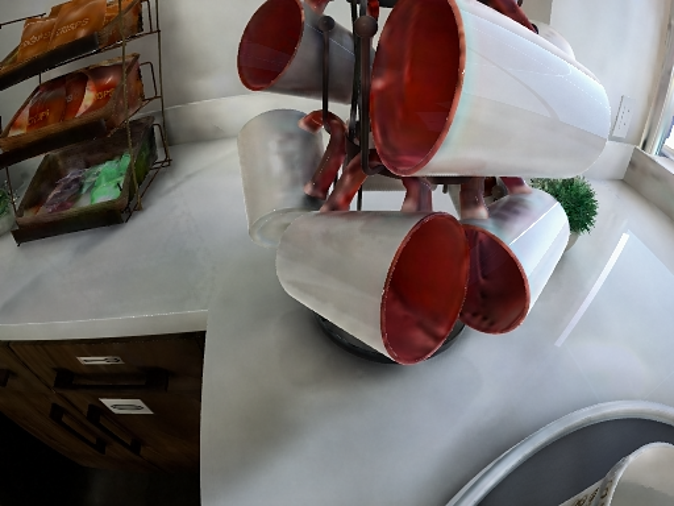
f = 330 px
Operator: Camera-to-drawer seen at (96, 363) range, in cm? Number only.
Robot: 39
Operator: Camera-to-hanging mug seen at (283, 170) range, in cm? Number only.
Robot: 27
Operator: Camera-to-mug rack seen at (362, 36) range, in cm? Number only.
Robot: 15
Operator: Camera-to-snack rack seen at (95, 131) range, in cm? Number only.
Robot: 43
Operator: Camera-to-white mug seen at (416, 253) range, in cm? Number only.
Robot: 23
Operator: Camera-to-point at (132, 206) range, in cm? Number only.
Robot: 56
